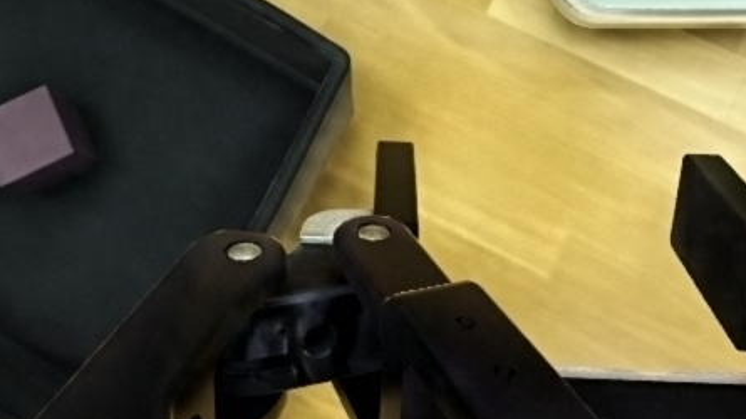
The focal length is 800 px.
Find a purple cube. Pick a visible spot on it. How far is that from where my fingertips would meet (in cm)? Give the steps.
Where the fingertips would meet: at (541, 182), depth ≈ 17.0 cm
Purple cube: at (34, 160), depth ≈ 25.3 cm
Forward = object depth - fingertip depth = 25.3 - 17.0 = 8.3 cm
Right of the fingertips ≈ -14.6 cm
Down from the fingertips ≈ 0.3 cm
Straight-line distance = sqrt(forward^2 + right^2 + down^2) = sqrt(8.3^2 + (-14.6)^2 + 0.3^2) = 16.8 cm
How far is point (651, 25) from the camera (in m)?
0.296
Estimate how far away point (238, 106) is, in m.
0.285
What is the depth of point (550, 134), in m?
0.296
